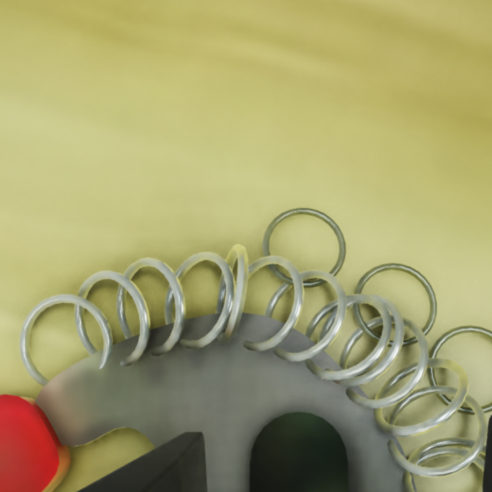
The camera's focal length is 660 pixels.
Should you shift left or right to be lined up with the grey keyring rack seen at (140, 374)?
left
Would moving the gripper 0.03 m in its pointing direction leave it still before the grey keyring rack? Write 1 for yes and 0 for no.
1
